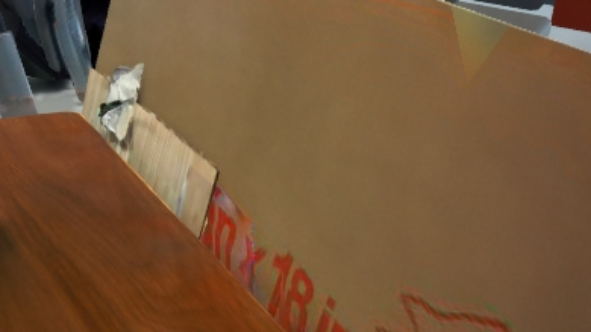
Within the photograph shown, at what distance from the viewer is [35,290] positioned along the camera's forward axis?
0.40 meters

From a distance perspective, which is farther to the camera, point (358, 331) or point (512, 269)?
point (358, 331)

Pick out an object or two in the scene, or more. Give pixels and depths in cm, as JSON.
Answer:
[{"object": "crumpled wrapper", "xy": [125, 78], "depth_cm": 60.3}]

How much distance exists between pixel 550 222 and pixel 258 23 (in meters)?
0.23

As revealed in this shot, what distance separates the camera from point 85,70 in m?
1.37

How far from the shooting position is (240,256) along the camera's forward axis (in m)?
0.47

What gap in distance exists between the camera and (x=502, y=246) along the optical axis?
315mm

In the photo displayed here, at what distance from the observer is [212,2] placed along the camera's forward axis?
0.51 meters

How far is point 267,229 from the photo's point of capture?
444 millimetres

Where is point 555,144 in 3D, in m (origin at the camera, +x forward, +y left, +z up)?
(0.299, -0.095, 0.008)

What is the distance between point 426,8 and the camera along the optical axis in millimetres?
358

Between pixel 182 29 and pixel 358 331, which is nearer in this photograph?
pixel 358 331

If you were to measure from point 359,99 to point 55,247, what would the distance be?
0.19 m

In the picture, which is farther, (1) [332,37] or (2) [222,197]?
(2) [222,197]

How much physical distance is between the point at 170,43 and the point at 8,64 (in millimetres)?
790

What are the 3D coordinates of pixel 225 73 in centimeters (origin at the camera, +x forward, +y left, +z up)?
(49.2, 4.3, 5.6)

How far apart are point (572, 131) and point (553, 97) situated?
0.050ft

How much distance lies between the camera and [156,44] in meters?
0.57
